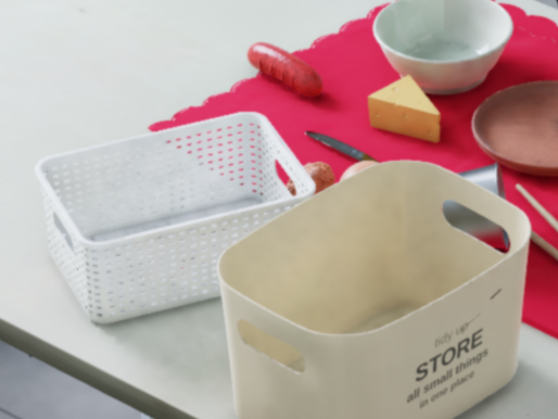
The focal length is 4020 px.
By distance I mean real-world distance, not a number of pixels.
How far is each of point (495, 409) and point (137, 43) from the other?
0.675 meters

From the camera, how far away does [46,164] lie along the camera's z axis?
3485 millimetres

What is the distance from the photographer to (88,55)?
3.799 metres

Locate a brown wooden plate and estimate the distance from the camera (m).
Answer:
(532, 123), 3.653 m

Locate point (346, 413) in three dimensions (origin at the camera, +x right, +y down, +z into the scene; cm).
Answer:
(5.4, 16.2, 320.3)

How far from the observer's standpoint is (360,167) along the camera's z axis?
3.536 meters

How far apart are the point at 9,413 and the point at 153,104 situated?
3.121 feet

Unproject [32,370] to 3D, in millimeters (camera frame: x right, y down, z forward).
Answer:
(-286, 187, 4662)

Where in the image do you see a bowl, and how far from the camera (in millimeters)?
(444, 22), 3774 millimeters

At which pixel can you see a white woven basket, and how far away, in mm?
(155,279), 3421 mm

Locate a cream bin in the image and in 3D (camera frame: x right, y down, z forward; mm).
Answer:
[353,364], at (59, 122, 3173)

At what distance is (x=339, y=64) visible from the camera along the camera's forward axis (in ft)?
12.350

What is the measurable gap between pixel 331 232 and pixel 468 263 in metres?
0.120

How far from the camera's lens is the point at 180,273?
3426mm

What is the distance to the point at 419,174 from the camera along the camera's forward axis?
3366 millimetres

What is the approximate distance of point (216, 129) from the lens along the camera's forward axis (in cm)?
353.4

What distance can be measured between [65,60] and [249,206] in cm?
31.6

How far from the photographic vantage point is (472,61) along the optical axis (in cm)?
367.1
